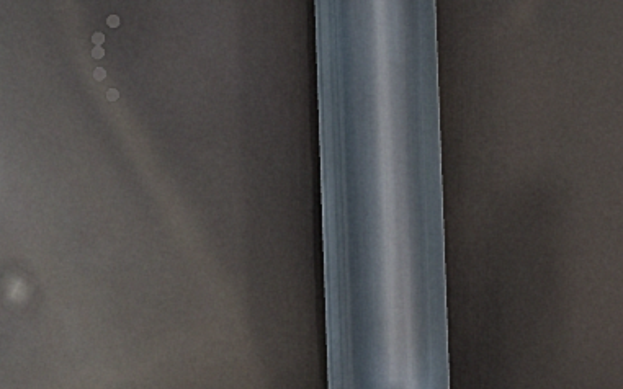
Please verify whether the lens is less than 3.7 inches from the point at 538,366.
no
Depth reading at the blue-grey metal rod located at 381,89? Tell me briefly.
5.3 inches from the camera.
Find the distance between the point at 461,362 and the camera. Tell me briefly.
It's about 5.9 inches away.
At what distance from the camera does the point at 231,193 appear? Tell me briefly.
Approximately 6.0 inches.
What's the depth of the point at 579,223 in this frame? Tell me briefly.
It's 5.7 inches away.
